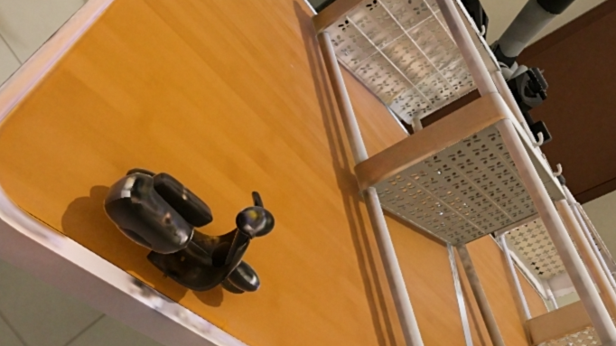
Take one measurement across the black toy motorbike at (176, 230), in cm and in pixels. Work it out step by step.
Real size ≈ 7.4 cm
Edges: (107, 216), (248, 245)
Apparent size = √((248 − 107)² + (245 − 216)²) = 144 px
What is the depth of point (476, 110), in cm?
50.6
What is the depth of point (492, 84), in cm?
51.3
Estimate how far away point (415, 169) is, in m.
0.55
